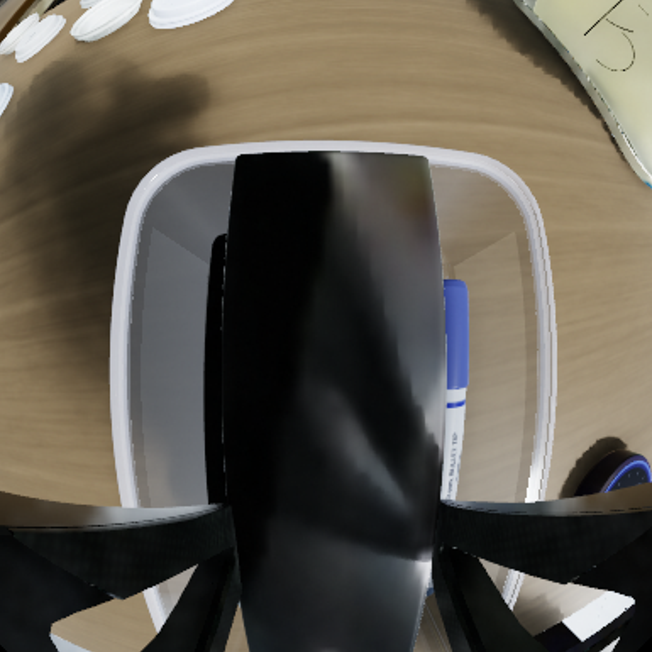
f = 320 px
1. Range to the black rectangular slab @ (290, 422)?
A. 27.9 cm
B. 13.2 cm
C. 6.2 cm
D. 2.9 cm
C
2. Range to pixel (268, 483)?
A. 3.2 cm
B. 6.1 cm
B
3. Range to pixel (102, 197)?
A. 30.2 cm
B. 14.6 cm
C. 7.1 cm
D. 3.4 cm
B
